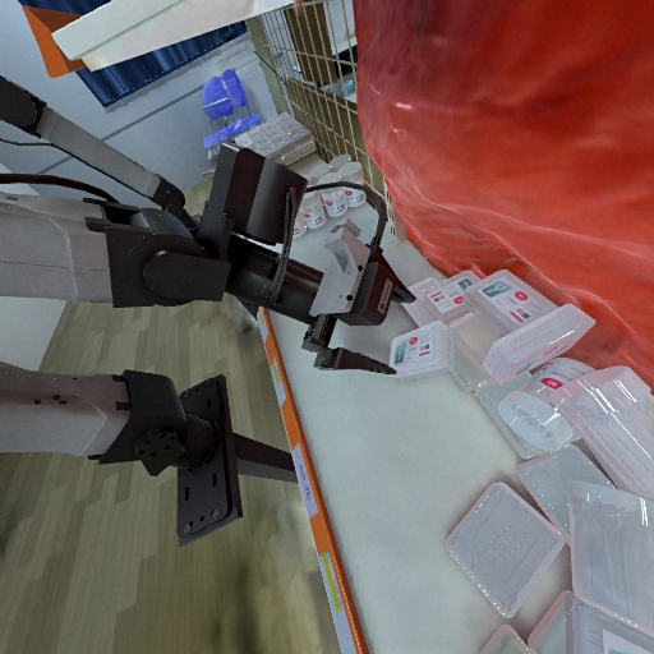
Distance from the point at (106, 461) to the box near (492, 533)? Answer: Estimated: 35.9 cm.
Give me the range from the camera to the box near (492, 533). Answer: 22.4 cm.
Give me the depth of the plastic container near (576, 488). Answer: It's roughly 19.9 cm from the lens.
